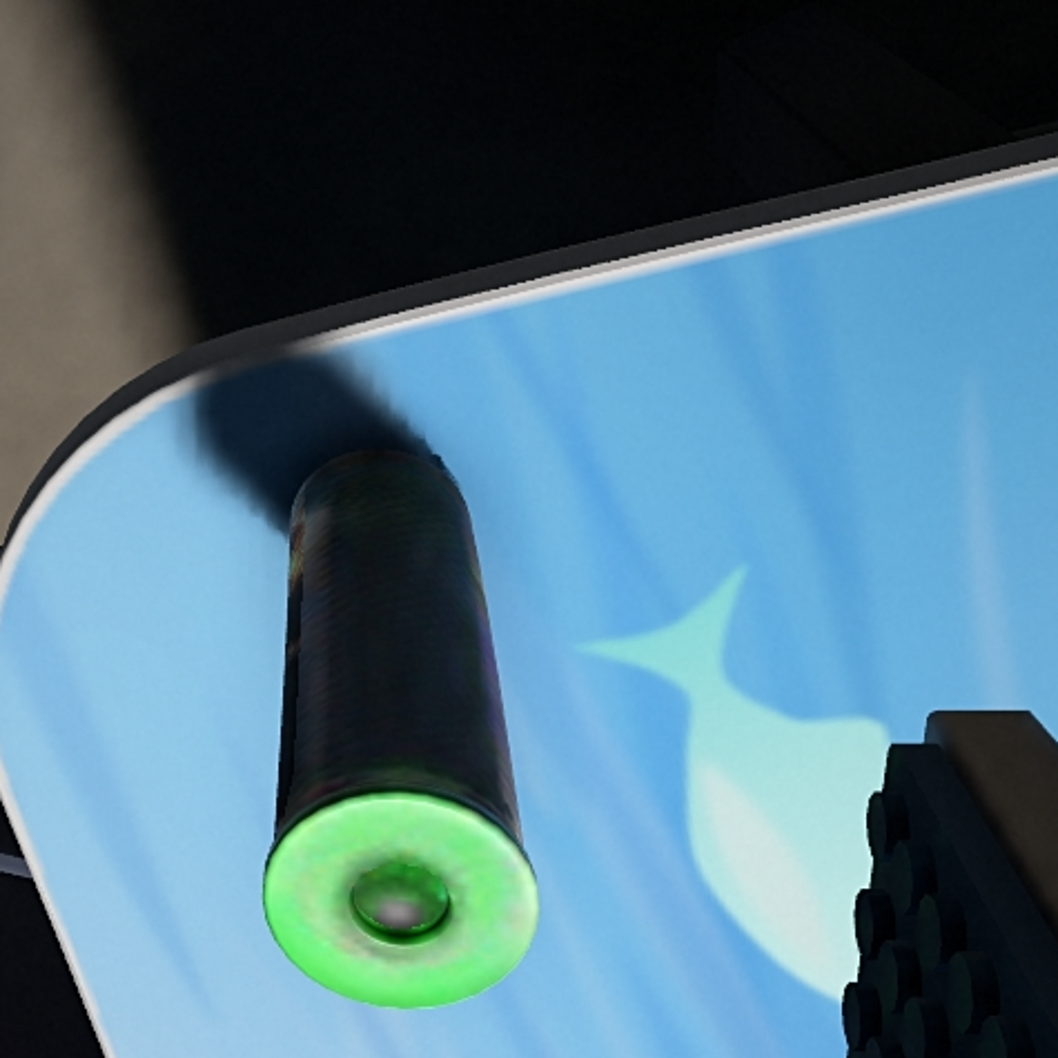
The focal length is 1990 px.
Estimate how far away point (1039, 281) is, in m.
0.20
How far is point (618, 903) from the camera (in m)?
0.23
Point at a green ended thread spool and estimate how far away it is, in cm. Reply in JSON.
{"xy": [388, 872], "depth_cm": 14.8}
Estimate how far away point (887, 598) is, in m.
0.21
